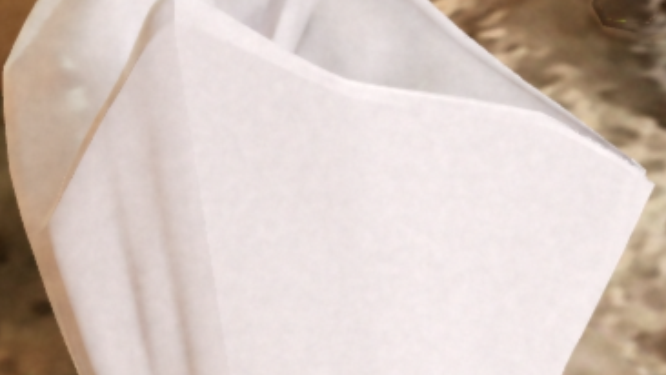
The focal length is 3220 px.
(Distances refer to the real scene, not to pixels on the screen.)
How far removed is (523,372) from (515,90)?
0.071 metres

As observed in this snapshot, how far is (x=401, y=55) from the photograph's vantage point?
0.805m

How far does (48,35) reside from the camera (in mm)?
803

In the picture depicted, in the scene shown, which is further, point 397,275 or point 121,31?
point 121,31

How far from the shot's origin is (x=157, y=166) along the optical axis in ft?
2.352

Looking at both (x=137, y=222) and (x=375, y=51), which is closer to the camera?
(x=137, y=222)

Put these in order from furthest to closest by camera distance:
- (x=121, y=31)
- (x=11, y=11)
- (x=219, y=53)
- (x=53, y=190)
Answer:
(x=11, y=11) > (x=121, y=31) > (x=53, y=190) > (x=219, y=53)

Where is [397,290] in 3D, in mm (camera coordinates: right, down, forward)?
(15, 24, 740)

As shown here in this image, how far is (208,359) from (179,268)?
0.078 feet

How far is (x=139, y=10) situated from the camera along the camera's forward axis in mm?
812

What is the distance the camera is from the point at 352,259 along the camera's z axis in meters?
0.733

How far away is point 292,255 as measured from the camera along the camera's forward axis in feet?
2.391

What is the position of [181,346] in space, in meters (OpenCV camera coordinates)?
(-0.035, 0.037, 0.738)

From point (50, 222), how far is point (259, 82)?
61mm

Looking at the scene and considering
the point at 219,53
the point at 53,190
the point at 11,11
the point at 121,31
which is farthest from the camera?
the point at 11,11

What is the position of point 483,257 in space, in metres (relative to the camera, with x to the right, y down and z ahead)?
(0.035, 0.016, 0.751)

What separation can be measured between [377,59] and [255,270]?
96 mm

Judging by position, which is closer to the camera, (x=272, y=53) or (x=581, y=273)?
(x=272, y=53)

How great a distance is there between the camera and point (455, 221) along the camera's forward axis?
741mm

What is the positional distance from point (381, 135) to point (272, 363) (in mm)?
60

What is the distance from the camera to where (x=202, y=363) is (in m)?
0.737

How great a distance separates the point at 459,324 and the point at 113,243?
0.281ft

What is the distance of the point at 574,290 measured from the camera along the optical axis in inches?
30.31
